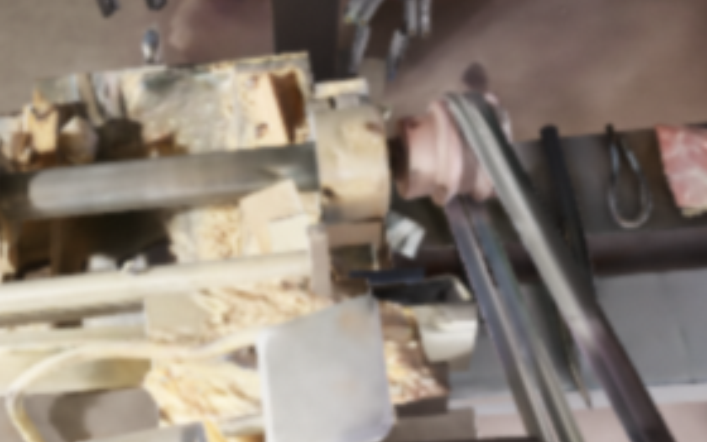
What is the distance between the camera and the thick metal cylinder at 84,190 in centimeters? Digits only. 55.8
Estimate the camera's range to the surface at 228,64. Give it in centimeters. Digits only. 73.0
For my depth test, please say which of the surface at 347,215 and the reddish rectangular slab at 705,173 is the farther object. reddish rectangular slab at 705,173
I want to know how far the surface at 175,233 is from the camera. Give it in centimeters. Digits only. 64.9
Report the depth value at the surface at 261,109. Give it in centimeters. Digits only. 67.8
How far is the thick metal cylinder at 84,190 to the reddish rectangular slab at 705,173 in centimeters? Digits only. 83.3
